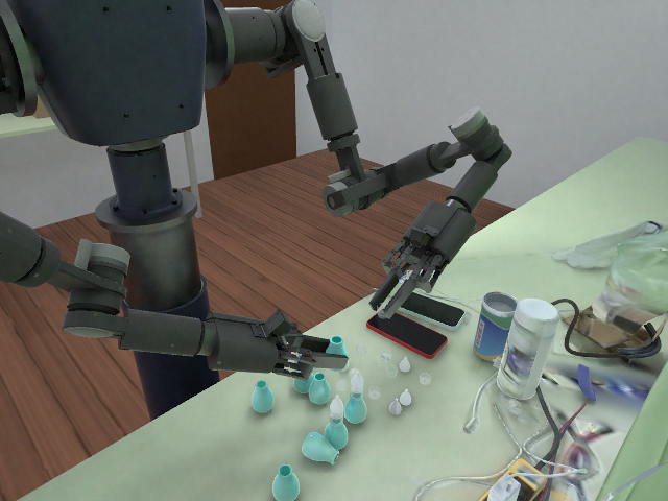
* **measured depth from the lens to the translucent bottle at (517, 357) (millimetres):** 758
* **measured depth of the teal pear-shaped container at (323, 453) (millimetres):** 667
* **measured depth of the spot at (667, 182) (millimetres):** 1740
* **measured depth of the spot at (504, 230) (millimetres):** 1361
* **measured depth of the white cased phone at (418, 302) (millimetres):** 1022
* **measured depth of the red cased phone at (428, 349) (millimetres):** 889
